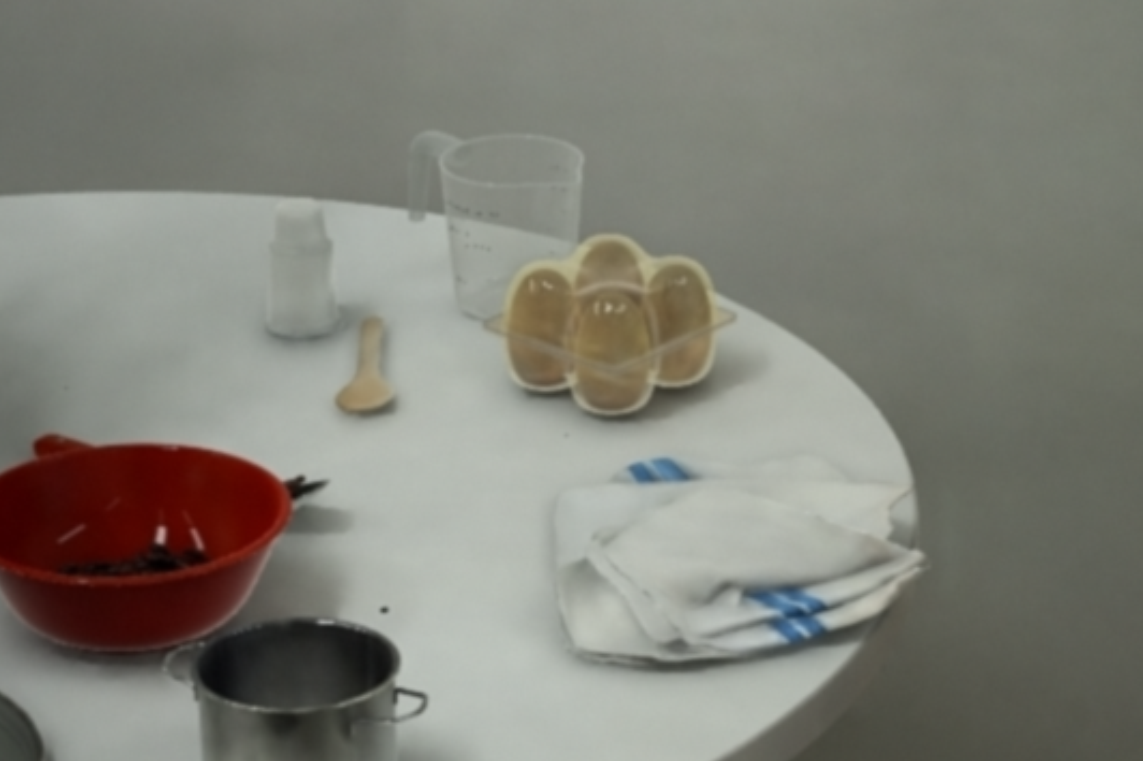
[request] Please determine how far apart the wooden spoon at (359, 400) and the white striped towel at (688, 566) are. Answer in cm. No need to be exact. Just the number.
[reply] 32
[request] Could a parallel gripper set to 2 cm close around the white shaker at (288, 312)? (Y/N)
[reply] N
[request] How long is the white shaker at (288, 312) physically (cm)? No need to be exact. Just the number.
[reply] 6
